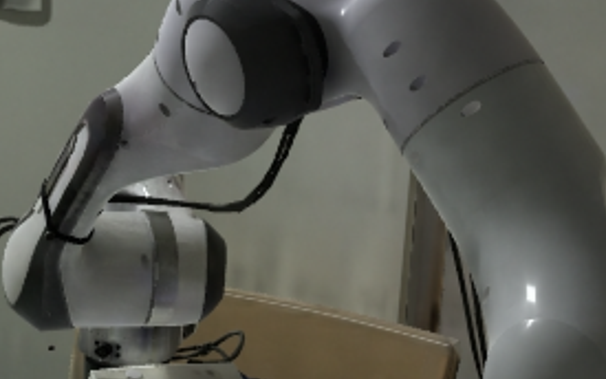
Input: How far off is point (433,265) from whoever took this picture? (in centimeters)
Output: 377 centimetres.
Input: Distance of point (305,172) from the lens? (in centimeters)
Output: 374 centimetres.
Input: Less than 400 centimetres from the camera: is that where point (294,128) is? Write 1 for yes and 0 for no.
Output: 1
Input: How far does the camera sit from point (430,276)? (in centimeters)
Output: 378 centimetres.
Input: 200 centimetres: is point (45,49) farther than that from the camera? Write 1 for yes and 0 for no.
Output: 1
